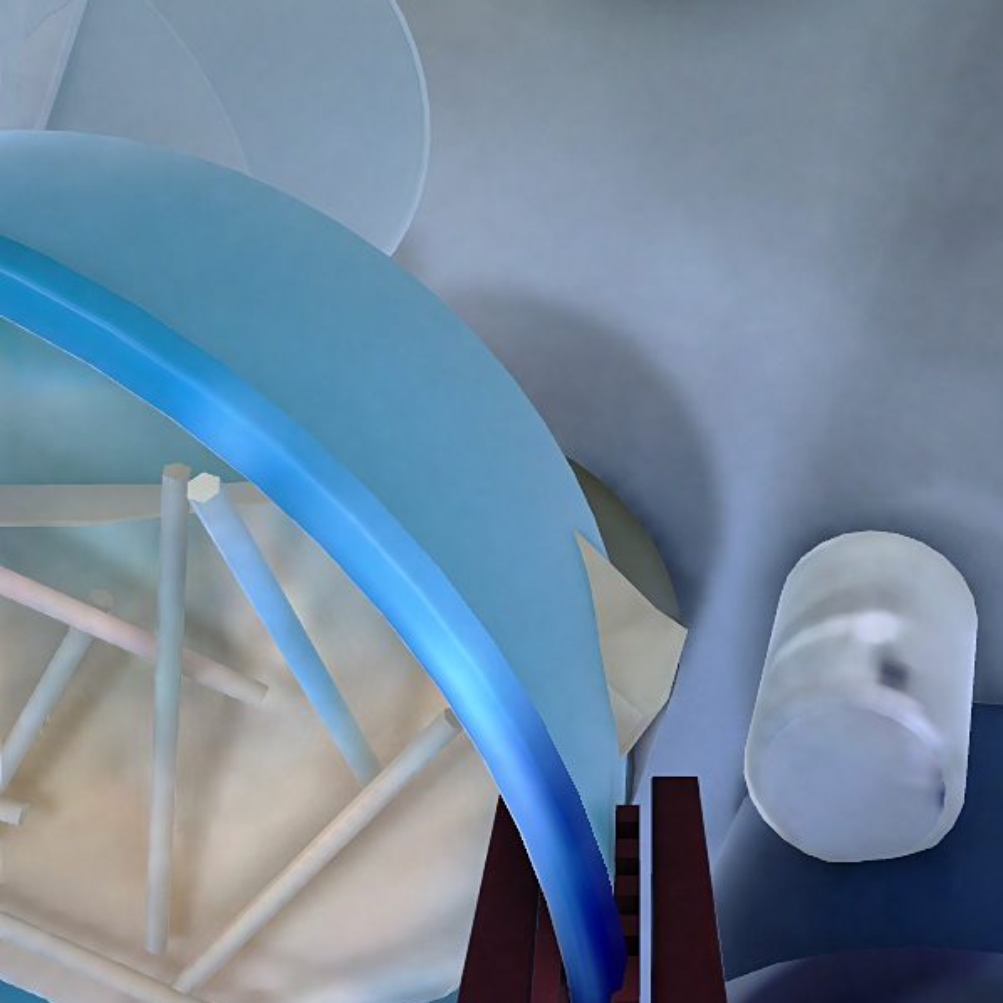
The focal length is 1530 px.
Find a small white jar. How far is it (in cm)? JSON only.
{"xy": [881, 660], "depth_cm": 26.7}
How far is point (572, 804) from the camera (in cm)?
10.7
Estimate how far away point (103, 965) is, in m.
0.15
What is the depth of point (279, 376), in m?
0.11
